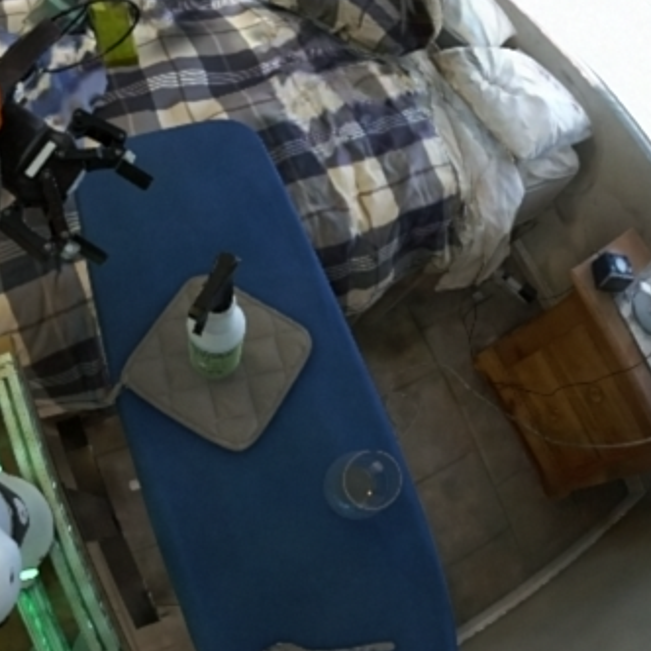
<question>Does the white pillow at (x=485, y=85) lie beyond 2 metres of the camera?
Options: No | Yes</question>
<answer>No</answer>
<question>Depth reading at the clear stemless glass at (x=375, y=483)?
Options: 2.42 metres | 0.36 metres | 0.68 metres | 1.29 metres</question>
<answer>0.68 metres</answer>
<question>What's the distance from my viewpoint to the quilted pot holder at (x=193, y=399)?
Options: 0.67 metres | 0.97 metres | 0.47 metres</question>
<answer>0.67 metres</answer>
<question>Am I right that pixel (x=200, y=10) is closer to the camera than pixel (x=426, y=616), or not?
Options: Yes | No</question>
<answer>No</answer>
